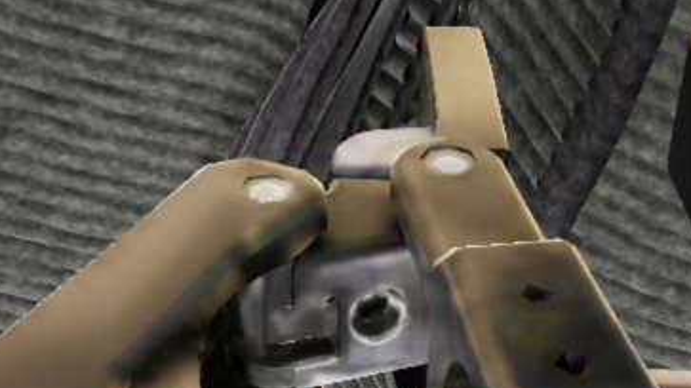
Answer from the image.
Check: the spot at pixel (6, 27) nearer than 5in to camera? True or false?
false
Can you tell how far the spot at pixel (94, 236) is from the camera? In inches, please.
Roughly 11.9in.
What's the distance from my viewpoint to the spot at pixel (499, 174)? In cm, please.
Estimated at 12.4cm.
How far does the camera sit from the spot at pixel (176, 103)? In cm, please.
I'd estimate 28.4cm.
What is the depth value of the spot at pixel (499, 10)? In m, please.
Roughly 0.265m from the viewpoint.
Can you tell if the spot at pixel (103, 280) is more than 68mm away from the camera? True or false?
true
